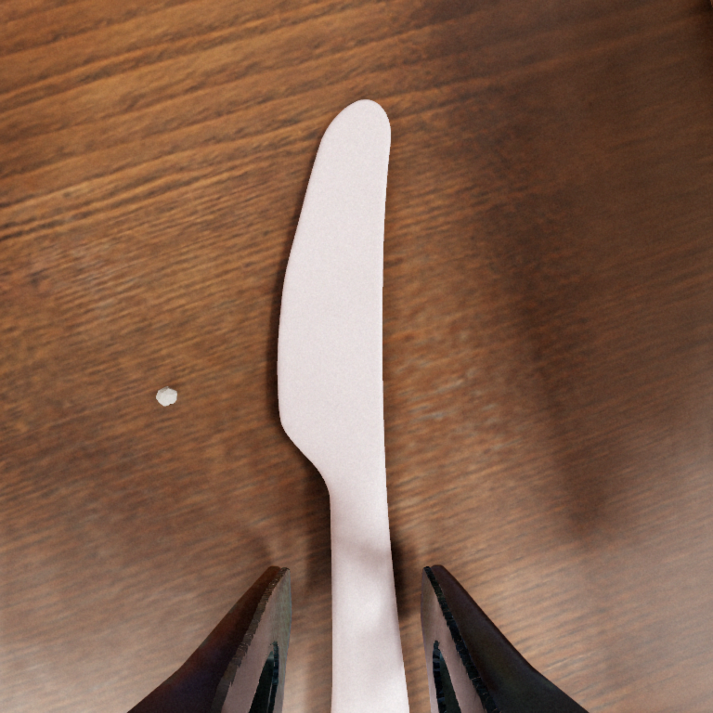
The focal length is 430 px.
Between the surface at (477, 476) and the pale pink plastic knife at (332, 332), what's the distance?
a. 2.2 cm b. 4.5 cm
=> b. 4.5 cm
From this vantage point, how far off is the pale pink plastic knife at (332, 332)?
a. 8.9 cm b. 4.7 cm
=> a. 8.9 cm
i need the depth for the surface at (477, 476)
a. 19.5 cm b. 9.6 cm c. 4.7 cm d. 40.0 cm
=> b. 9.6 cm
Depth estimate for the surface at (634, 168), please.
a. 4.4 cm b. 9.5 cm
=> b. 9.5 cm
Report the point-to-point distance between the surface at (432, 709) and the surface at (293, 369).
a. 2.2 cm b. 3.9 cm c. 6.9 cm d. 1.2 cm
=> c. 6.9 cm
